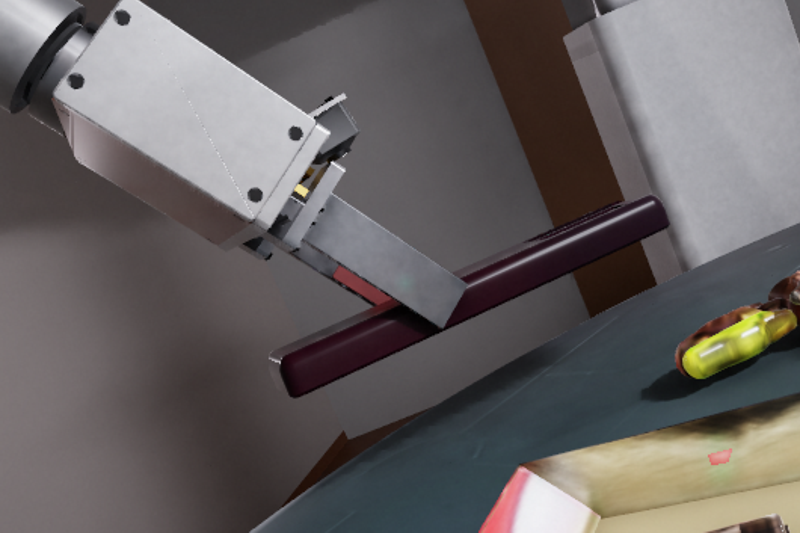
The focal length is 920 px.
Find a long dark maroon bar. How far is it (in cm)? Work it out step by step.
Position in the image: (369, 332)
Edge pixels: (273, 379), (664, 208)
Size in pixels = √((664 − 273)² + (379 − 208)²) = 427 px
Actual size ≈ 19.8 cm
Distance from the camera = focal length × actual size / size in pixels = 920 × 19.8 / 427 = 42.7 cm
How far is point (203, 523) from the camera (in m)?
2.206
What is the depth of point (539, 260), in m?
0.418
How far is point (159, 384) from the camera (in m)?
2.227
